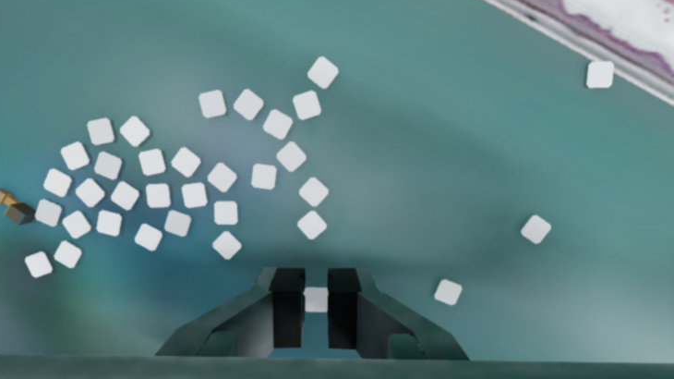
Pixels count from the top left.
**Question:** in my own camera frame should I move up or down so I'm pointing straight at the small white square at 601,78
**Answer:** up

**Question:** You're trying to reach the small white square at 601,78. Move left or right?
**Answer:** right

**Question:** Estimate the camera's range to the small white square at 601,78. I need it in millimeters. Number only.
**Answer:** 89

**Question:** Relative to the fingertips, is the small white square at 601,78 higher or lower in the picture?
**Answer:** higher

